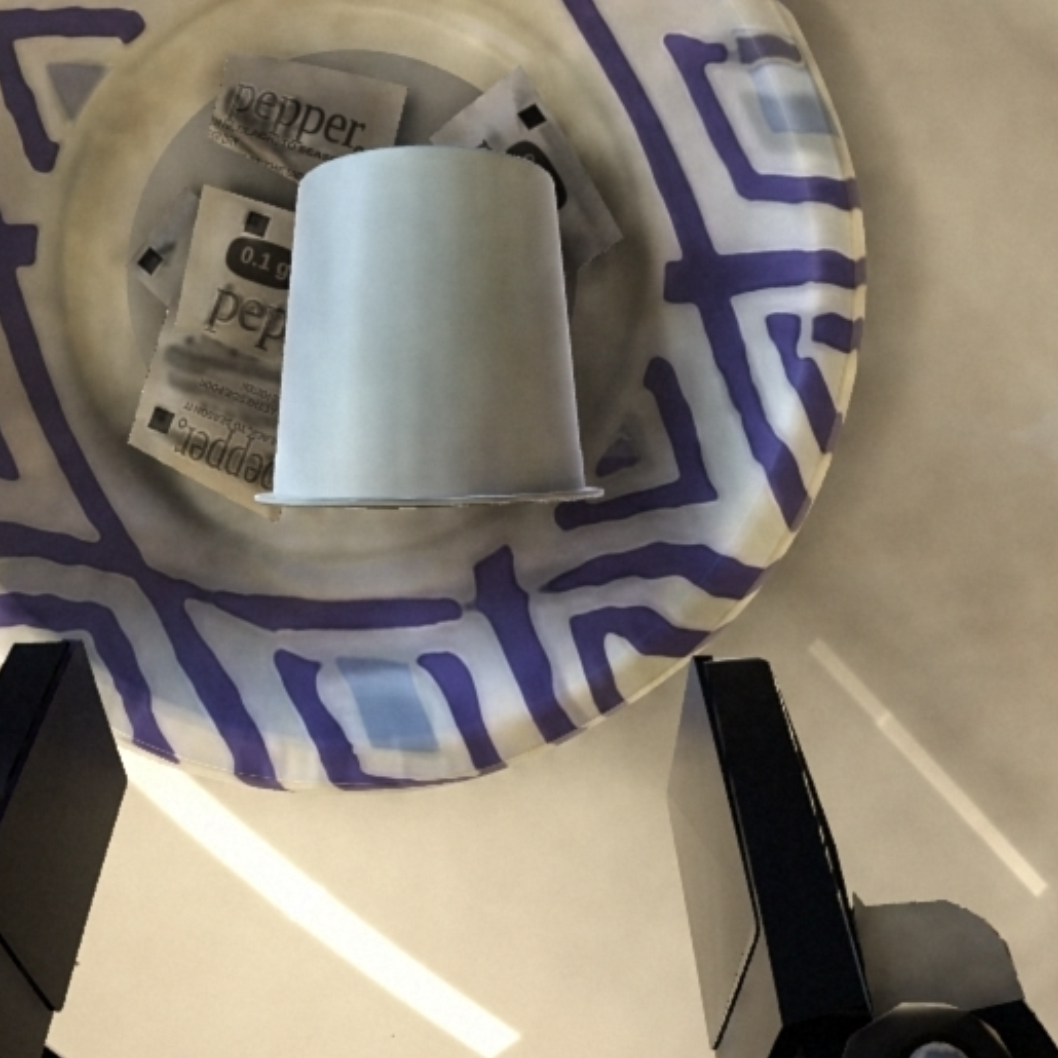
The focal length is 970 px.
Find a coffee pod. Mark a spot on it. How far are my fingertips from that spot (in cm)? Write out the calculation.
Where the fingertips would meet: at (397, 705), depth ~ 9.2 cm
Coffee pod: at (432, 335), depth ~ 11.7 cm
Forward = object depth - fingertip depth = 11.7 - 9.2 = 2.5 cm
Right of the fingertips ~ 0.2 cm
Down from the fingertips ~ -3.8 cm
Straight-line distance = sqrt(forward**2 + right**2 + down**2) = sqrt(2.5**2 + 0.2**2 + (-3.8)**2) = 4.6 cm
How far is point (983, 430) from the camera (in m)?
0.17
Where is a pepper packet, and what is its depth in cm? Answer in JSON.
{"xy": [284, 118], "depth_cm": 15.3}
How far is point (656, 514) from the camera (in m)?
0.14
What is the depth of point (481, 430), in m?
0.12
